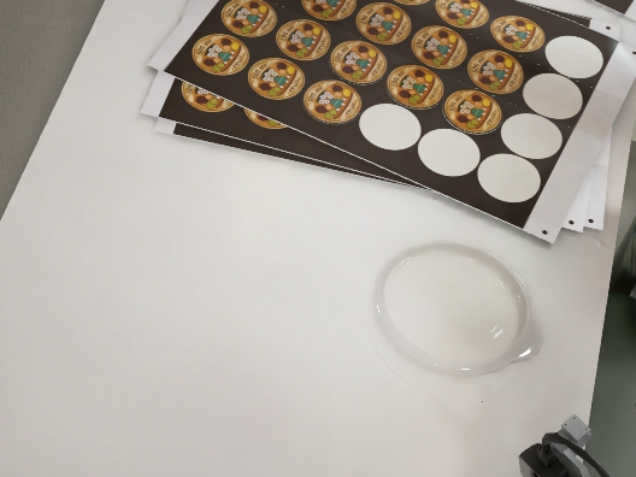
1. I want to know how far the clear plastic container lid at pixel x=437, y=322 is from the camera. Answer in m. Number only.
1.41
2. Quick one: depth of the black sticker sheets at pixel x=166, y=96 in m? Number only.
1.55
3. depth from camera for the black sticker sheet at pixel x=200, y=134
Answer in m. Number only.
1.52
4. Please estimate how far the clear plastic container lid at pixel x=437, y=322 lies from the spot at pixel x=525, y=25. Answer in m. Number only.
0.42
